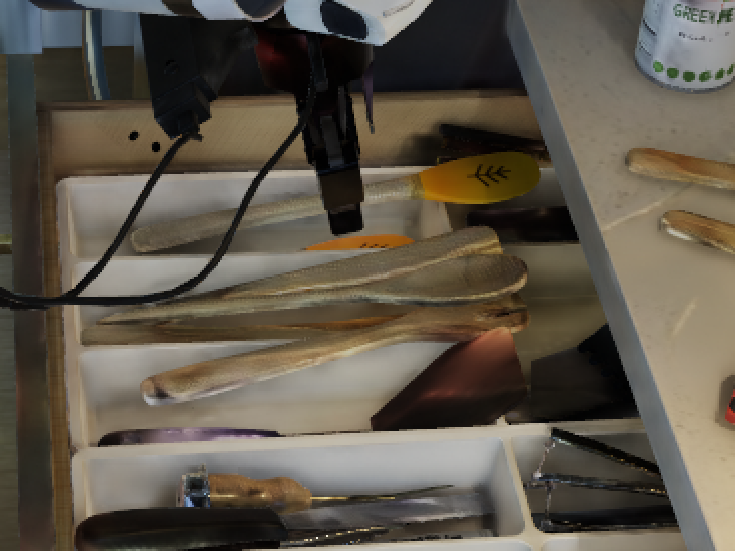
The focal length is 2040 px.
Is the camera closer to the surface at (165, 99) than to the wooden spoon located at (447, 275)? yes
Tell me how far into the scene the large yellow spatula located at (481, 179) sits, measured from the camera. No need to be exact. 1.5 meters
How much distance separates the camera from the tin can located at (697, 35)? No need to be exact. 1.4 meters
Let me know whether the surface at (449, 427) is farther from the camera than 0.6 meters. yes
What's the distance to the surface at (53, 195) from the camera position? No need to be exact. 1.4 meters
Distance from camera to the surface at (233, 251) minus distance to the surface at (337, 59): what is it? No need to be exact. 0.3 meters
How far away does the surface at (87, 389) sit from the point where this was shot? No need to be exact. 1.4 meters
Please report the distance between the lens and the surface at (25, 365). No need to be exact. 1.2 meters
